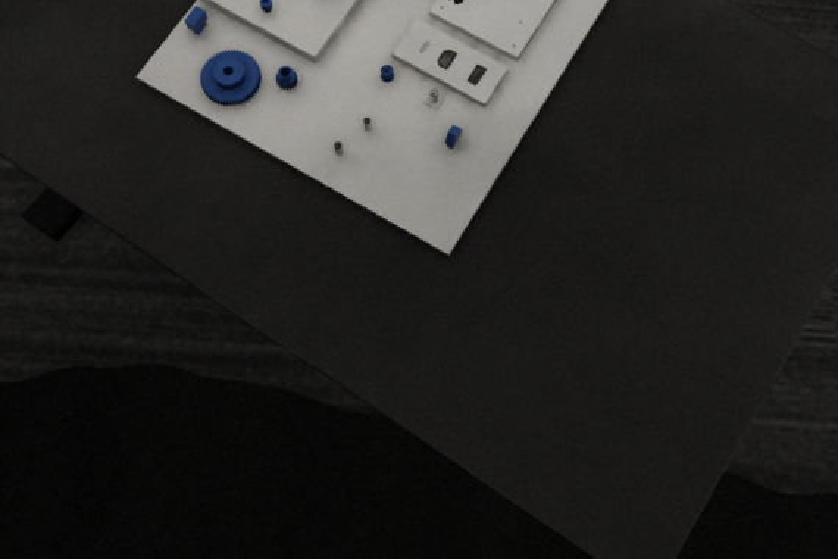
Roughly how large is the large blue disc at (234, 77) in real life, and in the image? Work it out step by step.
Real size ≈ 6.4 cm
Endpoints: (199, 77), (261, 77)
Apparent size = 261 - 199 = 62 px
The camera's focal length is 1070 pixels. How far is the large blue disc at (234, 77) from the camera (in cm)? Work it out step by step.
Depth = focal length * real size / apparent size = 1070 * 6.4 / 62 = 110.5 cm
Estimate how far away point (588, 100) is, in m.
1.140
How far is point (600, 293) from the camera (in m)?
1.064
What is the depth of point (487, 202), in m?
1.094
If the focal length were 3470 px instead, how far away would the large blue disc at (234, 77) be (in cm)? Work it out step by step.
Depth = focal length * real size / apparent size = 3470 * 6.4 / 62 = 358.2 cm
